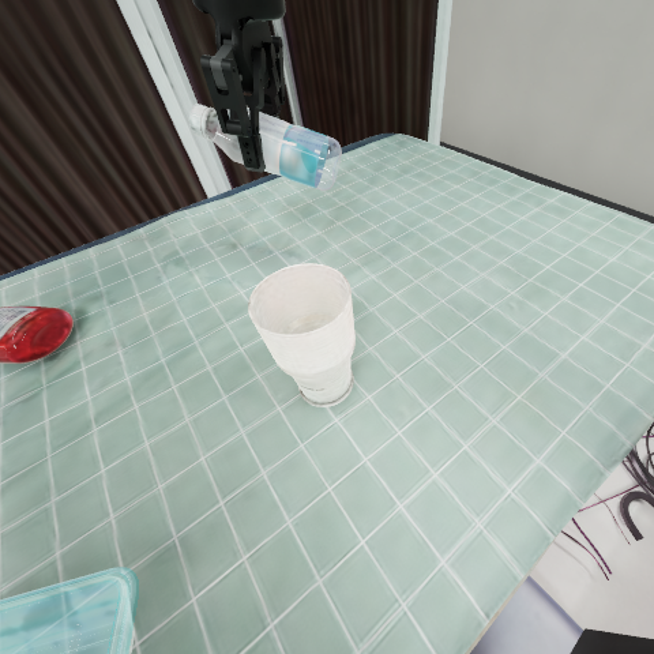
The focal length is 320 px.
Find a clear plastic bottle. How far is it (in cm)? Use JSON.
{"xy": [303, 166], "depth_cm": 34.3}
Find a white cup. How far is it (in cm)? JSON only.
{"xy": [304, 345], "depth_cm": 23.0}
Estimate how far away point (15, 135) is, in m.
0.61
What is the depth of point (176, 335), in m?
0.40
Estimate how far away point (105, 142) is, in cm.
68.4
